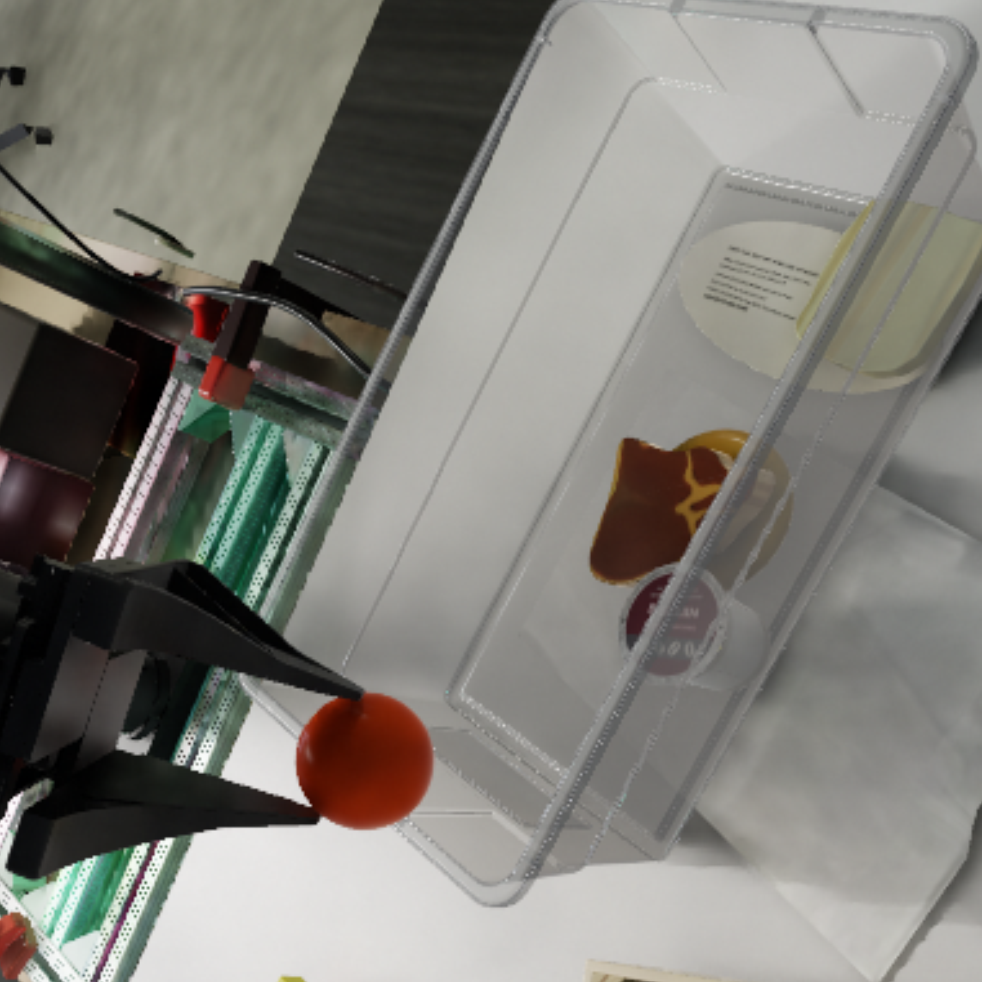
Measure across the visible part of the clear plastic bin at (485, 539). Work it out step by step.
Physical size: about 34.0 cm
Edge pixels: (417, 851), (840, 6)
Apparent size = sqrt((840 - 417)^2 + (851 - 6)^2) = 945 px
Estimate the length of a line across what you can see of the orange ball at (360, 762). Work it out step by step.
Physical size: about 4.9 cm
Edge pixels: (296, 778), (432, 746)
Apparent size = sqrt((432 - 296)^2 + (778 - 746)^2) = 140 px
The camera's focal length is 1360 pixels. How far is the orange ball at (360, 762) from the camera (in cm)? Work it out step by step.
Distance = focal length * physical size / apparent size = 1360 * 4.9 / 140 = 47.6 cm
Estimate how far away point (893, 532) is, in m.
0.53
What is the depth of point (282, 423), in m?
0.98
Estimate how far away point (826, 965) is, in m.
0.51
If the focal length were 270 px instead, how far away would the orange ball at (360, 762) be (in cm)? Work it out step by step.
Distance = focal length * physical size / apparent size = 270 * 4.9 / 140 = 9.4 cm
